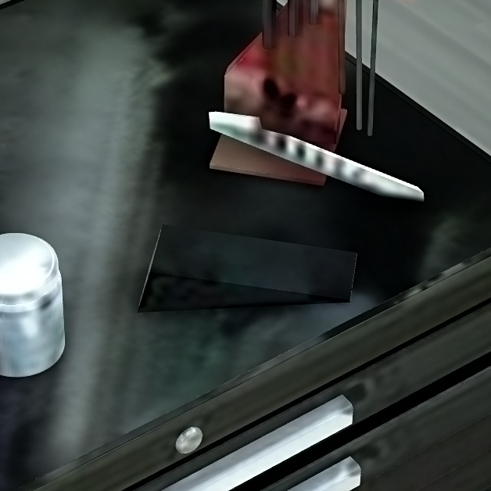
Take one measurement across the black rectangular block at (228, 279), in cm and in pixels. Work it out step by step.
Real size ≈ 14.1 cm
Opposite edges: (148, 268), (351, 297)
Size in the image = sqrt((351 - 148)^2 + (297 - 268)^2) = 205 px
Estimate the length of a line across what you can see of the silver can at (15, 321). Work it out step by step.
Real size ≈ 9.4 cm
Opposite edges: (11, 232), (19, 376)
Size in the image = sqrt((19 - 11)^2 + (376 - 232)^2) = 144 px
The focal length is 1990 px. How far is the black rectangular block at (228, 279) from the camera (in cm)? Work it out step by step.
Distance = focal length * real size / size in the image = 1990 * 14.1 / 205 = 136.9 cm
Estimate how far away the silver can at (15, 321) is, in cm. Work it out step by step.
Distance = focal length * real size / size in the image = 1990 * 9.4 / 144 = 129.9 cm
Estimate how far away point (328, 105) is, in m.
1.453
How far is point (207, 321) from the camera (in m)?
1.338
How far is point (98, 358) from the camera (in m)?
1.315
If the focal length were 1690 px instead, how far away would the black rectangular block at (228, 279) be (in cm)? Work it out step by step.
Distance = focal length * real size / size in the image = 1690 * 14.1 / 205 = 116.2 cm
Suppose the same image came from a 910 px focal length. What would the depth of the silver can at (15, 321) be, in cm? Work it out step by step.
Distance = focal length * real size / size in the image = 910 * 9.4 / 144 = 59.4 cm
